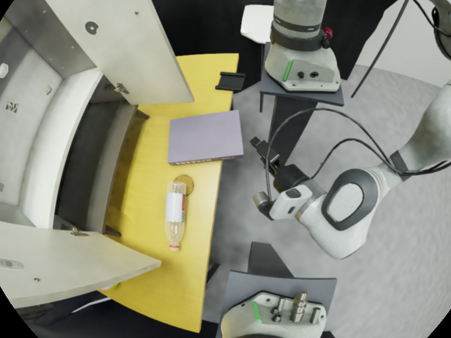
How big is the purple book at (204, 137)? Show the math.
True span ~ 26.0 cm
Edges: (168, 141), (241, 133)
Span in pixels = sqrt((241 - 168)**2 + (141 - 133)**2) = 73 px
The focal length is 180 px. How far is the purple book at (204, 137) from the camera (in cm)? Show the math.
Depth = focal length * true span / span in pixels = 180 * 26.0 / 73 = 64.1 cm
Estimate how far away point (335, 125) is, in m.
1.42
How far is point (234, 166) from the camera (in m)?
1.39
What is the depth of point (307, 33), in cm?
30.9
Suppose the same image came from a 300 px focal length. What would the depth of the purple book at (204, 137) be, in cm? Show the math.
Depth = focal length * true span / span in pixels = 300 * 26.0 / 73 = 106.8 cm
